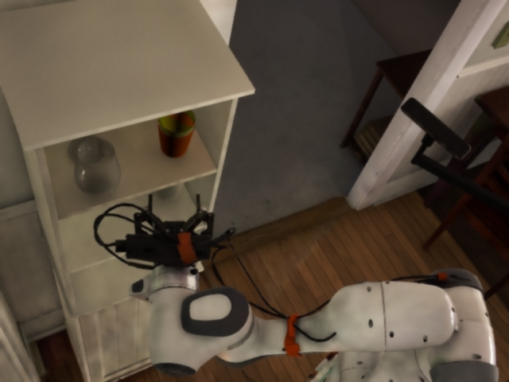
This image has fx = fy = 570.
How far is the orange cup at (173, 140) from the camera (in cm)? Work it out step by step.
Actual span ≈ 6.3 cm
Endpoints: (159, 139), (190, 142)
Apparent span = √((190 − 159)² + (142 − 139)²) = 31 px
Depth = focal length × actual span / apparent span = 570 × 6.3 / 31 = 115.8 cm
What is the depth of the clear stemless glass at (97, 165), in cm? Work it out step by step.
Actual span ≈ 11.7 cm
Endpoints: (97, 137), (97, 197)
Apparent span = 197 − 137 = 60 px
Depth = focal length × actual span / apparent span = 570 × 11.7 / 60 = 111.2 cm
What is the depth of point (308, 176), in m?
3.00
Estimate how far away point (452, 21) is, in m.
2.01
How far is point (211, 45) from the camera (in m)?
1.08
